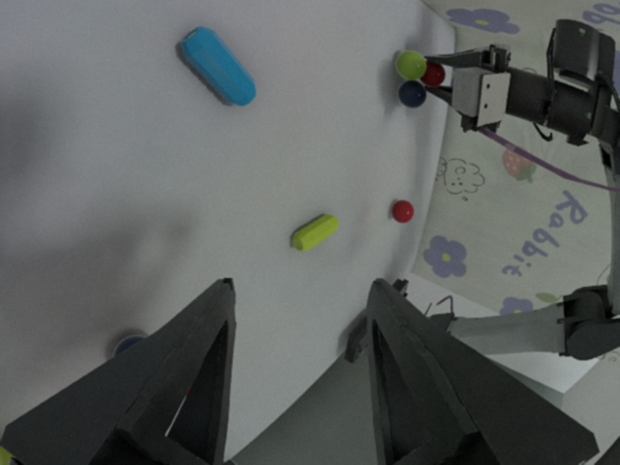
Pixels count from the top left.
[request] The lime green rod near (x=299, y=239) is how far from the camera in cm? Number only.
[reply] 24.3
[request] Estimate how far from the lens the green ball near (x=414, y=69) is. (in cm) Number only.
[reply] 26.1
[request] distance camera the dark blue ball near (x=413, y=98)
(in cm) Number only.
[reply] 28.7
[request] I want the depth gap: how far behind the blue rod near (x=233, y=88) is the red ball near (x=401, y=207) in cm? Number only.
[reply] 26.7
